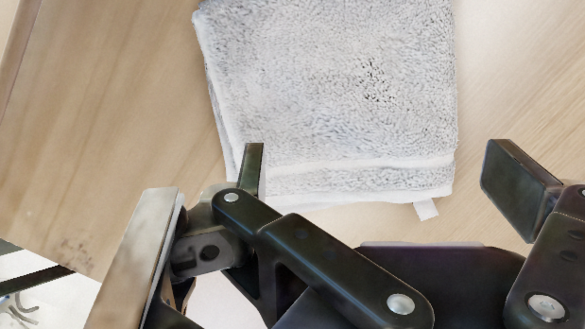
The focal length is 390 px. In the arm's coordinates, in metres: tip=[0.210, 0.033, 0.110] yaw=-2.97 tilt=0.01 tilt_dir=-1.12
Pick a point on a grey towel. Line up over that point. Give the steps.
Grey towel: pixel (332, 83)
Where the gripper would land: (339, 77)
Gap right in the image ≈ -0.005 m
Gap up in the image ≈ -0.004 m
Image right, in the arm's axes = (cos(yaw), sin(yaw)) = (cos(-2.97), sin(-2.97)) = (-0.985, -0.171)
Image up, in the arm's axes = (-sin(yaw), cos(yaw)) = (0.171, -0.985)
Move = gap right * image right + gap up * image up = -0.005 * (-0.985, -0.171) + (-0.004) * (0.171, -0.985) = (0.004, 0.005) m
Target = tip + move = (0.210, 0.033) + (0.004, 0.005) = (0.214, 0.038) m
Length of the move = sqrt(0.004^2 + 0.005^2) = 0.006 m
Lined up before moving (within 0.02 m)? 0.006 < 0.02, so yes
